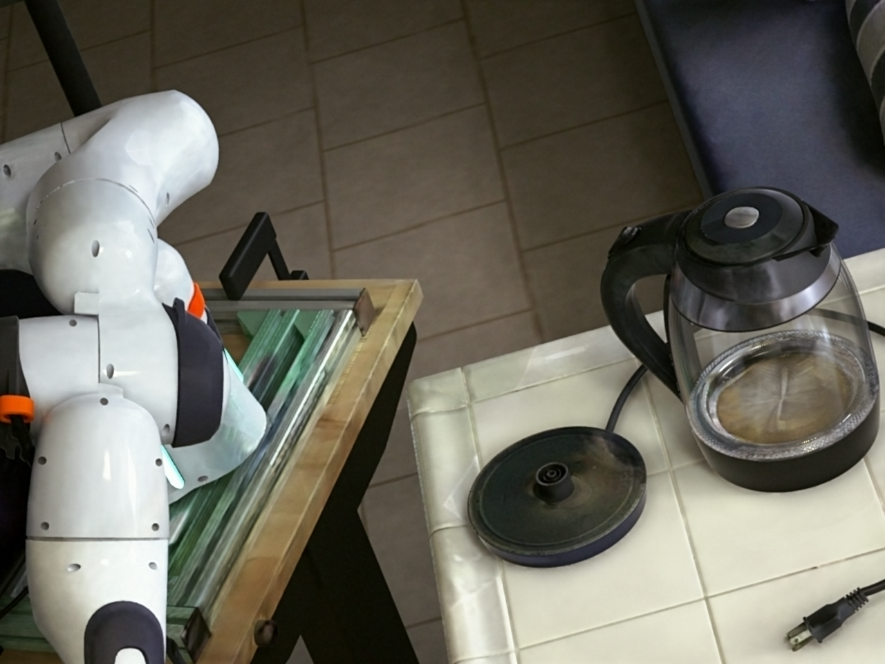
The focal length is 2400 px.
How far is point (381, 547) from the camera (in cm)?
340.5
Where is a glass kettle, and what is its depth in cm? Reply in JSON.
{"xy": [798, 407], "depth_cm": 186.5}
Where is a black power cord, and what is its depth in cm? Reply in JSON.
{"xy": [827, 615], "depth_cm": 178.4}
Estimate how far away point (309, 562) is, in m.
2.41
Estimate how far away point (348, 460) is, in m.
2.49
